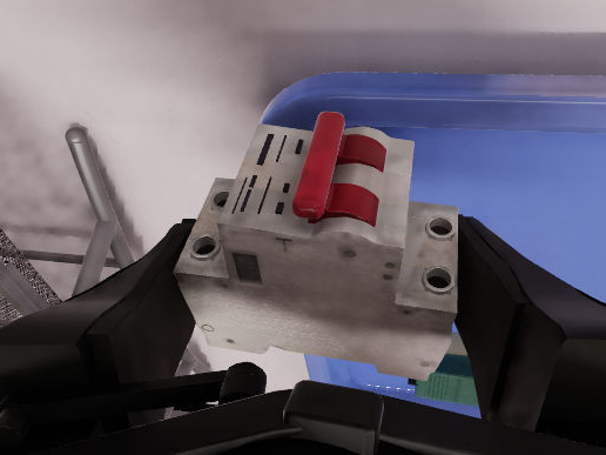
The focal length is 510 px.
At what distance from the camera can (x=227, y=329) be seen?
0.159 meters

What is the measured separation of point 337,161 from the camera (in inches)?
4.95

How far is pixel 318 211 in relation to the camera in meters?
0.110

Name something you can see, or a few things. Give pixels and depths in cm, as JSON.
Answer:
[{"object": "white circuit breaker", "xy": [335, 227], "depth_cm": 11.3}]

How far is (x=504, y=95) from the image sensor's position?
159 millimetres

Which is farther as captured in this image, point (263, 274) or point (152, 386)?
point (263, 274)

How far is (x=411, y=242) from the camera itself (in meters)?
0.141

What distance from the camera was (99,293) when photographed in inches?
4.71

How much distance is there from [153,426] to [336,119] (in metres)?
0.080

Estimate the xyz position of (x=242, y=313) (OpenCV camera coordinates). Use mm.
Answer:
(-17, 25, 149)

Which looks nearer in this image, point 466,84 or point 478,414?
point 466,84

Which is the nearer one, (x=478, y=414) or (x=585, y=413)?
(x=585, y=413)

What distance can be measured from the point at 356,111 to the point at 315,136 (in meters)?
0.056

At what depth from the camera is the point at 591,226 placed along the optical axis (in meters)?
0.235

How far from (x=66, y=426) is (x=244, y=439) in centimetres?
4.7

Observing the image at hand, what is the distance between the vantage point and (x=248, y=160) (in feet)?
0.431

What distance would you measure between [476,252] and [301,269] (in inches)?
1.79

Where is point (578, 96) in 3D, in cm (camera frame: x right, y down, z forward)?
(8.6, -4.1, 15.4)
